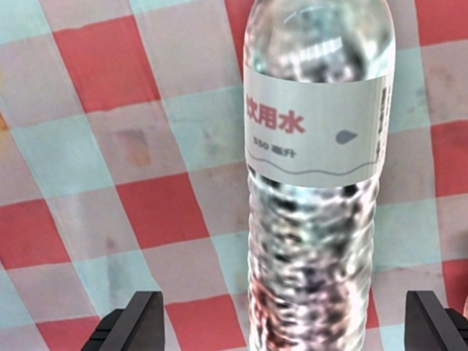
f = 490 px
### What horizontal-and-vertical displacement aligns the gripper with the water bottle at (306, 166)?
right by 0.008 m / up by 0.038 m

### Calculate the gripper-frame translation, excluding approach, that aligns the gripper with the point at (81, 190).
left by 0.104 m / up by 0.008 m

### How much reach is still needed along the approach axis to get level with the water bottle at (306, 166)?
0.036 m

